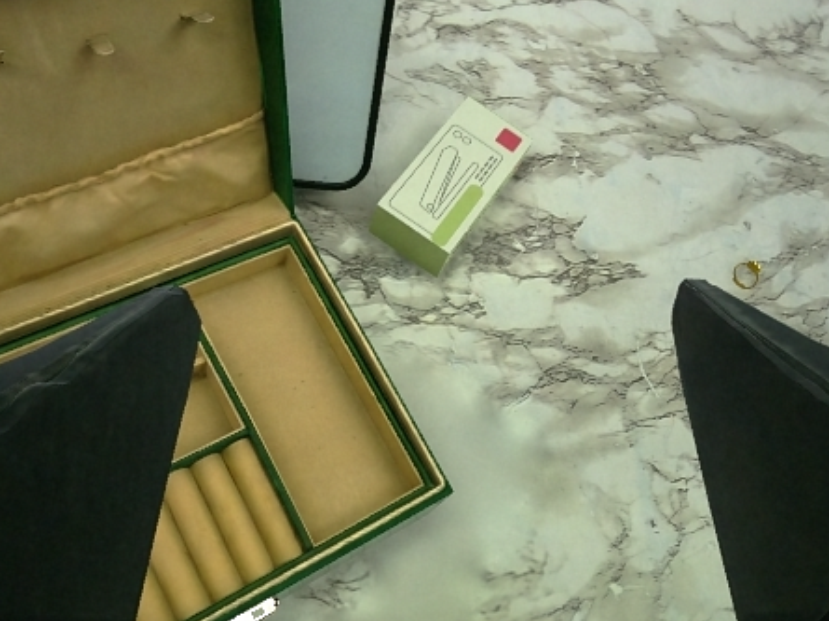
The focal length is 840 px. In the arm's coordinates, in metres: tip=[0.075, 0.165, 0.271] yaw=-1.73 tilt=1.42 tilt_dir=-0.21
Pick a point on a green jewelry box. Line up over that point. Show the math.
Green jewelry box: at (148, 32)
Spot straight below the gripper: (296, 542)
Gap right in the image ≈ -0.085 m
Gap up in the image ≈ 0.192 m
Image right, in the arm's axes = (cos(yaw), sin(yaw)) = (cos(-1.73), sin(-1.73)) = (-0.159, -0.987)
Image up, in the arm's axes = (-sin(yaw), cos(yaw)) = (0.987, -0.159)
Move = gap right × image right + gap up × image up = -0.085 × (-0.159, -0.987) + 0.192 × (0.987, -0.159) = (0.203, 0.053) m
New position = tip + move = (0.075, 0.165) + (0.203, 0.053) = (0.278, 0.218) m
Distance to move = √(0.203² + 0.053²) = 0.210 m
Lined up before moving (within 0.02 m)? 0.210 ≥ 0.02, so no
